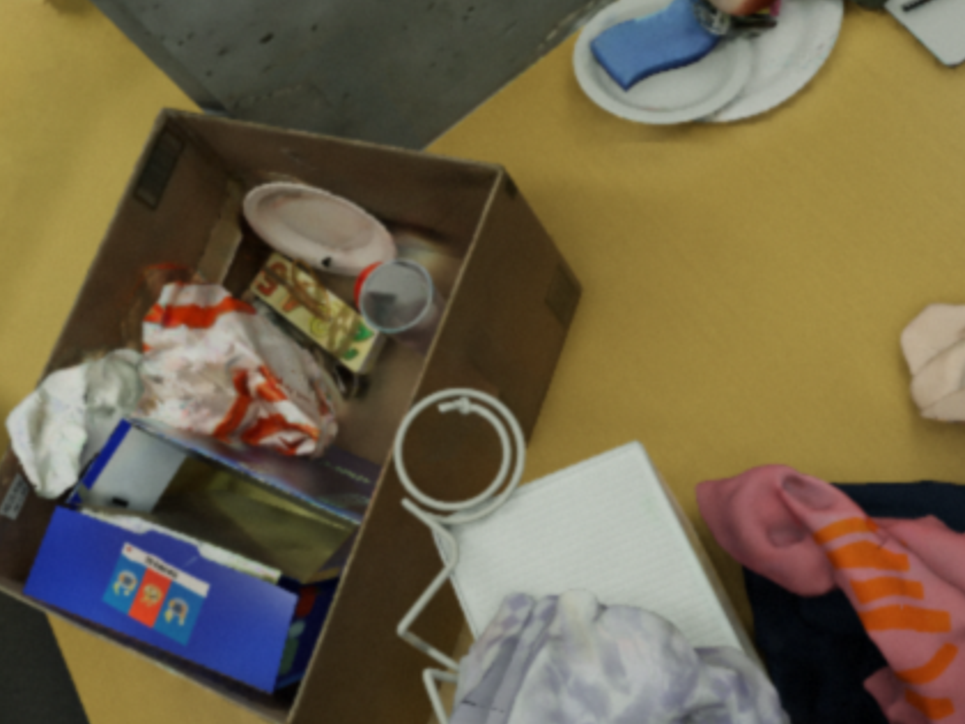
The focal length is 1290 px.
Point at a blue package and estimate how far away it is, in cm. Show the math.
Pixel: (281, 624)
Endpoints: (158, 647), (198, 540)
Span in the image = √((198 - 158)² + (647 - 540)²) = 114 px
True span ≈ 9.1 cm
Distance = focal length × true span / span in the image = 1290 × 9.1 / 114 = 103.0 cm
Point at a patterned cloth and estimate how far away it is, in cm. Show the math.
Pixel: (720, 702)
Endpoints: (455, 701), (778, 701)
Span in the image = 778 - 455 = 323 px
True span ≈ 18.6 cm
Distance = focal length × true span / span in the image = 1290 × 18.6 / 323 = 74.3 cm
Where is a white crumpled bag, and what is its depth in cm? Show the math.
Pixel: (42, 433)
Endpoints: (22, 466), (137, 351)
Span in the image = √((137 - 22)² + (466 - 351)²) = 163 px
True span ≈ 15.6 cm
Distance = focal length × true span / span in the image = 1290 × 15.6 / 163 = 123.5 cm
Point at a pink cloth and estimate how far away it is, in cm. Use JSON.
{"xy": [945, 624], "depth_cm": 88.1}
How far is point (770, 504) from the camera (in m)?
1.004
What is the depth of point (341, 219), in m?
1.314
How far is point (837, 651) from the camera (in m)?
1.015
